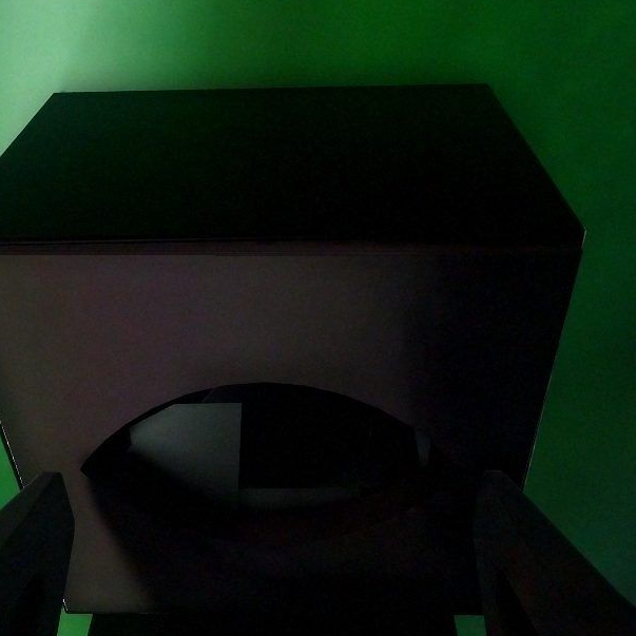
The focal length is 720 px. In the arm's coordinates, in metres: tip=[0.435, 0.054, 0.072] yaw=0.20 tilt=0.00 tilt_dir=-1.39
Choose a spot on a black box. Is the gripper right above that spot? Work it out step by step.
Black box: at (437, 147)
Going straight down, the gripper lands at: (275, 424)
Gap right in the image ≈ 0.029 m
Gap up in the image ≈ 0.045 m
Image right, in the arm's axes = (cos(yaw), sin(yaw)) = (cos(0.20), sin(0.20)) = (0.980, 0.199)
Image up, in the arm's axes = (-sin(yaw), cos(yaw)) = (-0.199, 0.980)
Move = gap right * image right + gap up * image up = 0.029 * (0.980, 0.199) + 0.045 * (-0.199, 0.980) = (0.019, 0.050) m
Goal = tip + move = (0.435, 0.054) + (0.019, 0.050) = (0.454, 0.104) m
Length of the move = sqrt(0.019^2 + 0.050^2) = 0.053 m
Lined up (within 0.02 m)? 0.053 >= 0.02, so no
